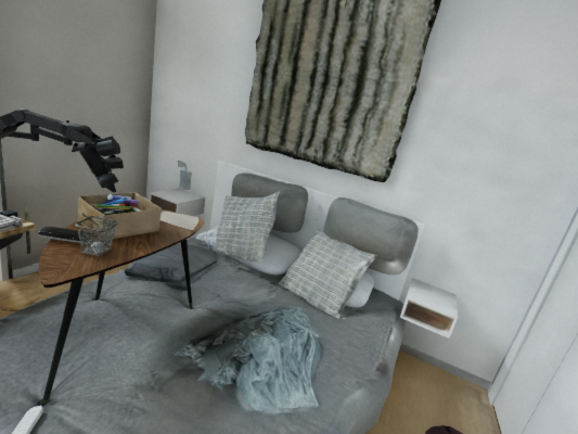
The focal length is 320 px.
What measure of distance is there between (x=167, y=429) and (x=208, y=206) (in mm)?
2022

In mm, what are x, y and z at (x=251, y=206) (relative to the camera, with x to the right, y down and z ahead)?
(-240, -67, 2104)

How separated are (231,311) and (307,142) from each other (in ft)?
4.205

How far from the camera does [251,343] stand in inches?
56.93

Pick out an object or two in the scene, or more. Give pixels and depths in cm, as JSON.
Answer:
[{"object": "wire mesh basket", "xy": [88, 251], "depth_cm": 115.6}, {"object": "light blue cloth", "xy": [245, 355], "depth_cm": 138.6}]

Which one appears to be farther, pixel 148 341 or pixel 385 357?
pixel 385 357

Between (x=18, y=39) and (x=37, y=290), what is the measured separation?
1.596 meters

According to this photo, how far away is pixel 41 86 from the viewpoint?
86.56 inches

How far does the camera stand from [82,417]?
109.0 centimetres

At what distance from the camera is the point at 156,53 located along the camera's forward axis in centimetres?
282.3

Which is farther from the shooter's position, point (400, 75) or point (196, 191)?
point (196, 191)

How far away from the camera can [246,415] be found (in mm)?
1151

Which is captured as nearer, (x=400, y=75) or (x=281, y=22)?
(x=400, y=75)

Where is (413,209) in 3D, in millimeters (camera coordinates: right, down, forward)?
(851, -48, 2113)

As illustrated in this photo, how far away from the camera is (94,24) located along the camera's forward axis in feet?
7.739

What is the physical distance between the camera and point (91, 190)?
2724 mm

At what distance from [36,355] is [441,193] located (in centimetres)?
219.0

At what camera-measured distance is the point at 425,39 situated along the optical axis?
1.862m
